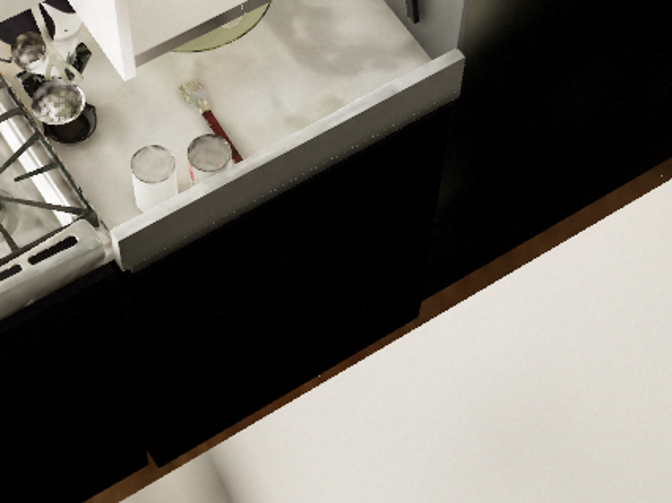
the spot at <295, 264> / the pastry brush at <199, 101> distance	0.4 metres
Euclidean the spot at <374, 201>–the spot at <581, 26>	0.5 metres
distance from camera to the spot at <207, 420>	3.6 metres
the spot at <156, 443> z distance from camera	3.5 metres
the pastry brush at <199, 101> camera depth	3.0 metres
straight-line distance the spot at <207, 420> to the spot at <122, 335>	0.5 metres
the spot at <156, 443> to the spot at <139, 82> straight line	0.9 metres
